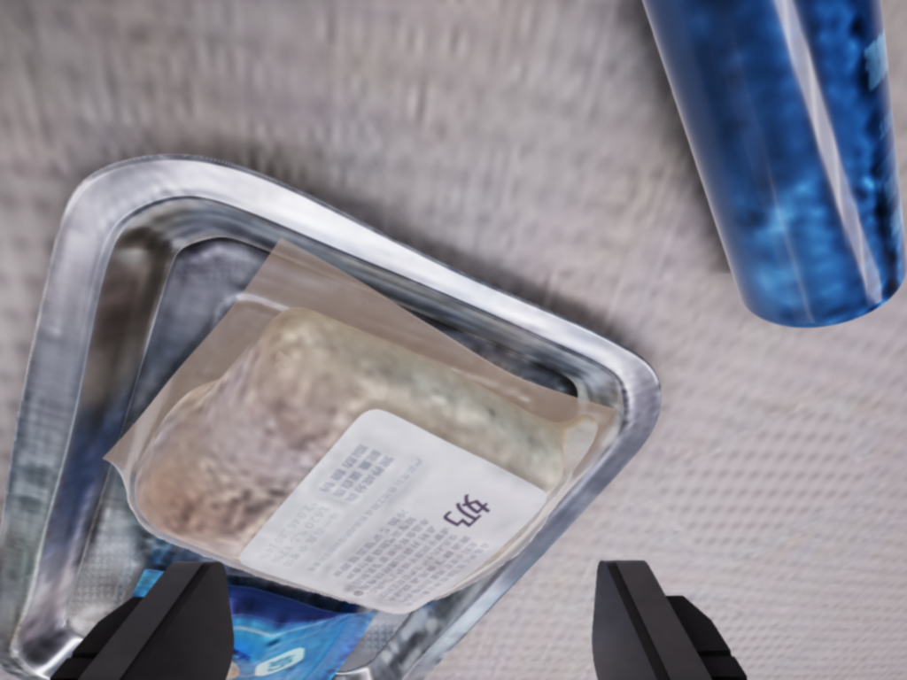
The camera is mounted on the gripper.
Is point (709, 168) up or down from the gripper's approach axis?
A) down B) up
B)
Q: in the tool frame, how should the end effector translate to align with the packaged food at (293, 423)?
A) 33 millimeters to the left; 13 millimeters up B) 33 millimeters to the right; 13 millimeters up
A)
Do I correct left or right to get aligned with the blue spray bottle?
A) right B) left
A)
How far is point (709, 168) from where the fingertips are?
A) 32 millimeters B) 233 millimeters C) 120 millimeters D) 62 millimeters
C)
